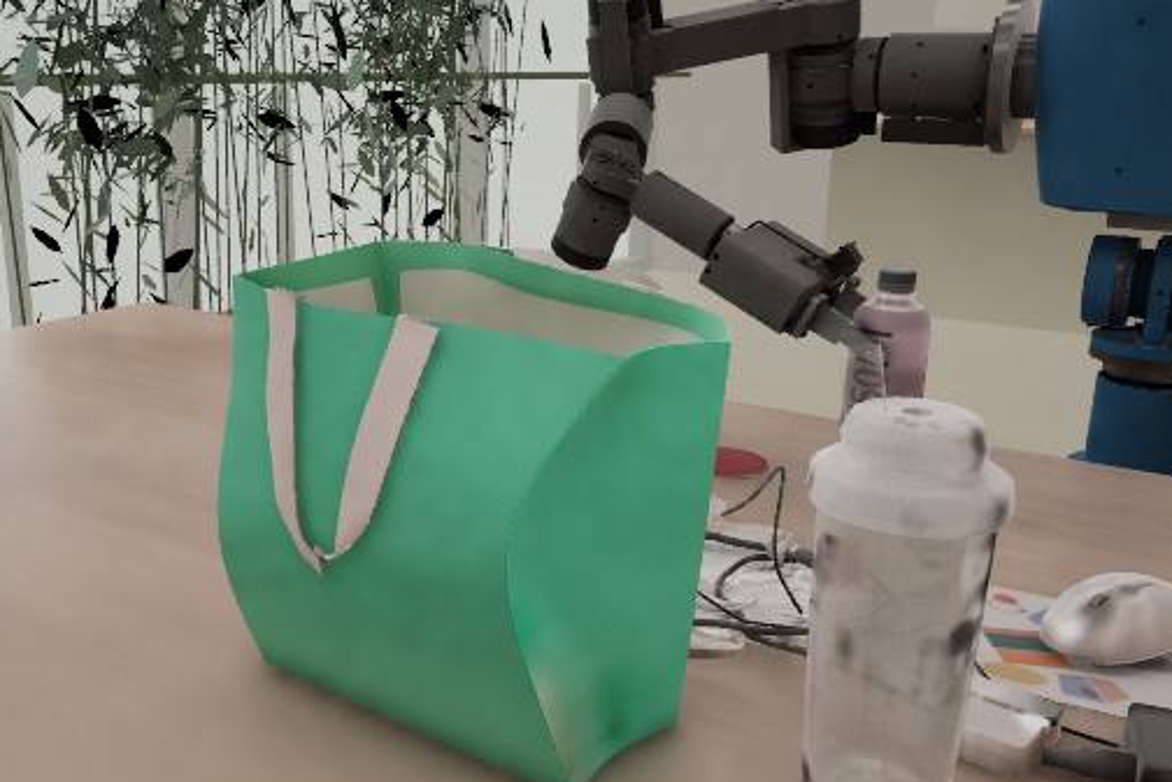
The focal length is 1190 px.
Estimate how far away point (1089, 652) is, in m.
0.742
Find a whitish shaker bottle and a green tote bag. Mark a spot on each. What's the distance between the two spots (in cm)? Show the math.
Whitish shaker bottle: pixel (875, 755), depth ≈ 56.9 cm
Green tote bag: pixel (405, 571), depth ≈ 57.7 cm
Difference across the image ≈ 24.2 cm
Depth difference = 57.7 − 56.9 = 0.8 cm
Straight-line distance = √(difference across the image² + depth difference²) = √(24.2² + 0.8²) = 24.2 cm
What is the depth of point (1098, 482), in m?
1.092
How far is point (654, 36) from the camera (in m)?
1.318
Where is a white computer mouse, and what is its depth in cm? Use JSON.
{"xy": [1149, 617], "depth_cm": 74.5}
